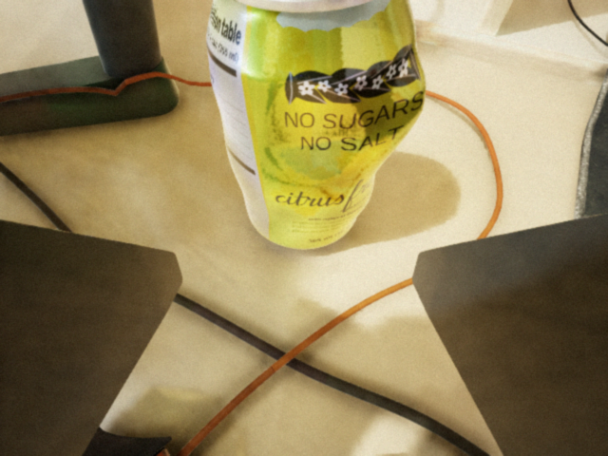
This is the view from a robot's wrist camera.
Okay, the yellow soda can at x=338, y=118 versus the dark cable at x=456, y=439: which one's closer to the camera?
The yellow soda can is the nearer one.
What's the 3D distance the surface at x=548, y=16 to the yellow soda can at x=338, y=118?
Best guess: 347 millimeters.
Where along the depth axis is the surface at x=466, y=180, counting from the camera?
Maybe 192 millimeters.
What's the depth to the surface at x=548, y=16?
Close to 281 millimeters.
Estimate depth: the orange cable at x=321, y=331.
That's 133 millimeters.
